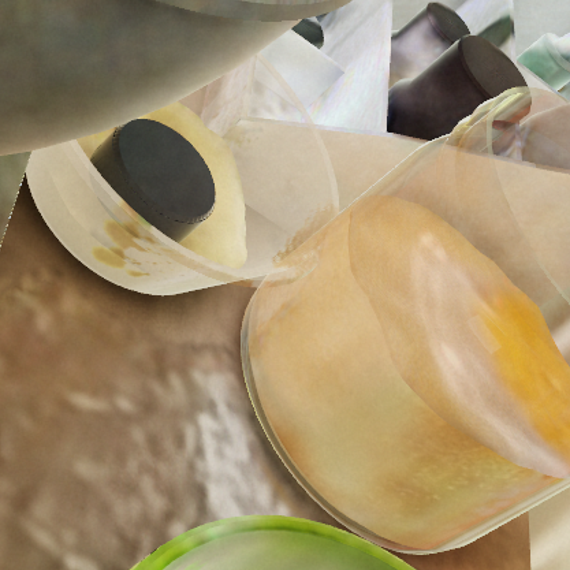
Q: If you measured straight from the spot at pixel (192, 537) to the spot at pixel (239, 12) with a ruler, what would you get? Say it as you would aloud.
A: one hundred fourteen millimetres
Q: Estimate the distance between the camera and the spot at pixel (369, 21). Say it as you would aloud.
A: five hundred fifty-seven millimetres
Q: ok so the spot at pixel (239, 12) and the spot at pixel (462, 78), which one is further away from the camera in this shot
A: the spot at pixel (462, 78)
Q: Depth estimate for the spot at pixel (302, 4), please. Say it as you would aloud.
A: two hundred eighty-four millimetres
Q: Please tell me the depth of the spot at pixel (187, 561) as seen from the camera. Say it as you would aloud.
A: three hundred sixteen millimetres
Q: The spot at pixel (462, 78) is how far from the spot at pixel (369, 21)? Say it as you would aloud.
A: seventy-six millimetres
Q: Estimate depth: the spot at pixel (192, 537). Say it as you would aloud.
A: three hundred thirteen millimetres
